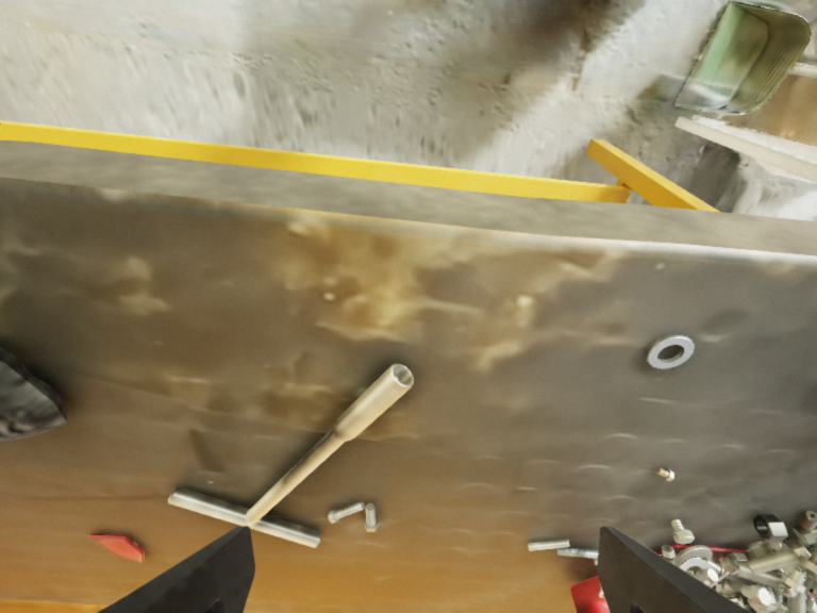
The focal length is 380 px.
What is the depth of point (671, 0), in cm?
87.3
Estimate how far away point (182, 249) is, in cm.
13.5
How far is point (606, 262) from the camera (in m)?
0.135
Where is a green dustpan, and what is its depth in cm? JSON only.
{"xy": [733, 85], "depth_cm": 96.7}
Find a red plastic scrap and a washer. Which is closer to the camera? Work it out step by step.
Red plastic scrap: at (132, 550), depth ≈ 28.0 cm
Washer: at (682, 341), depth ≈ 15.3 cm
Depths: 15.3 < 28.0
Closer: washer
